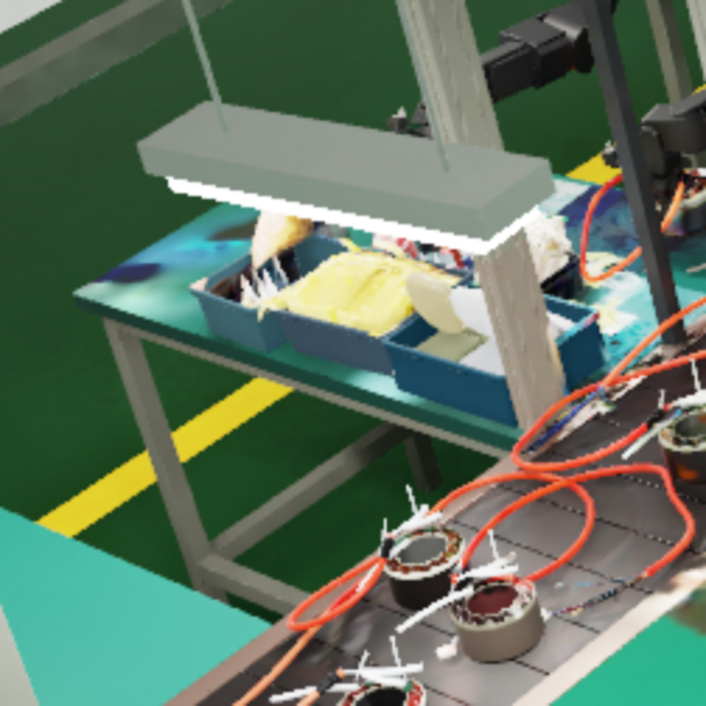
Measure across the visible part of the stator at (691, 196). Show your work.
Real span ≈ 10.6 cm
Edge pixels: (687, 234), (695, 171)
Apparent span = √((695 - 687)² + (234 - 171)²) = 64 px
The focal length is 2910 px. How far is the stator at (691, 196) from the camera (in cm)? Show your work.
Depth = focal length × real span / apparent span = 2910 × 10.6 / 64 = 482.0 cm
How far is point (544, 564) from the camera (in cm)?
406.9
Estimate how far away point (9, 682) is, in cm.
316.7
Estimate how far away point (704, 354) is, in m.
4.437
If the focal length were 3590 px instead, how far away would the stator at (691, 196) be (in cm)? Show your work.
Depth = focal length × real span / apparent span = 3590 × 10.6 / 64 = 594.6 cm
